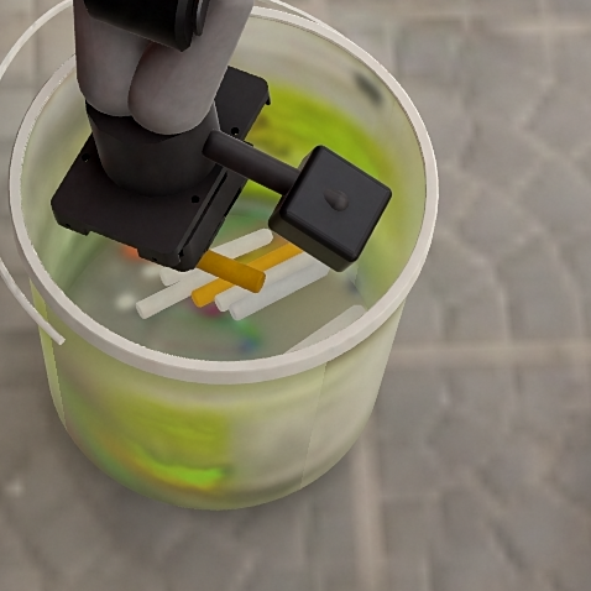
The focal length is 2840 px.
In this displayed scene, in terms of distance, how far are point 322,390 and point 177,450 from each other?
0.282 ft

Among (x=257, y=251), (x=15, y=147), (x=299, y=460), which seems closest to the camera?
(x=15, y=147)

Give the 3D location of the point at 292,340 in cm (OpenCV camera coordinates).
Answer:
(-0.2, 2.3, 147.3)

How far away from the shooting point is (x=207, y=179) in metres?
1.29

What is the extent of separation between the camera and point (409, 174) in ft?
4.40

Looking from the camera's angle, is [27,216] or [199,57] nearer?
[199,57]

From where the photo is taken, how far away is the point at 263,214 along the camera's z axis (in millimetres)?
1501

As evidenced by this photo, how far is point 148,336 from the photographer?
4.827 ft

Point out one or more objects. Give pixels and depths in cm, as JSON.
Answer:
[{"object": "yellow chalk stick", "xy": [207, 262], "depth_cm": 138.3}, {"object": "white chalk", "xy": [266, 234], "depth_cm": 149.3}]

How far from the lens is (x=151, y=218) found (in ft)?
4.22

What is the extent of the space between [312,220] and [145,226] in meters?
0.08

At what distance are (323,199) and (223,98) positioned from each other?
0.268 ft

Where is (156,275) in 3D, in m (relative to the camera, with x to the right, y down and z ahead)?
(-0.073, -0.011, 1.489)

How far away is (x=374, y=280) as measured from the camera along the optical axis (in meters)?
1.46

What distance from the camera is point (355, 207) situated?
1271 millimetres

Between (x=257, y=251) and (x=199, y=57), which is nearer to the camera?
(x=199, y=57)

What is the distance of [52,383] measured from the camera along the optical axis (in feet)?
4.65

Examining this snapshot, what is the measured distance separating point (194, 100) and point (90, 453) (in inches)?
10.15
